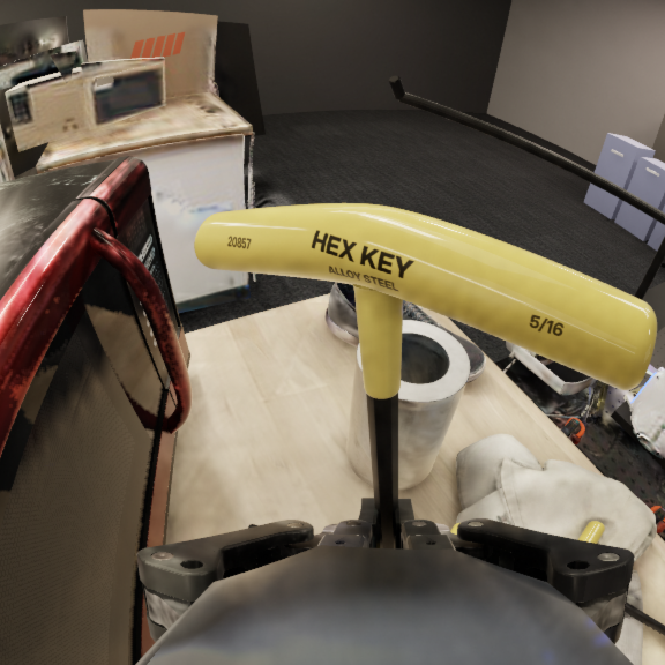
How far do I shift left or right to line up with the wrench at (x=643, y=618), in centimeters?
26.0cm right.
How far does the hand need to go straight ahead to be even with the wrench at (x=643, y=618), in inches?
Approx. 6.4in.
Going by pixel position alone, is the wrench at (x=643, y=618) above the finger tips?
No.
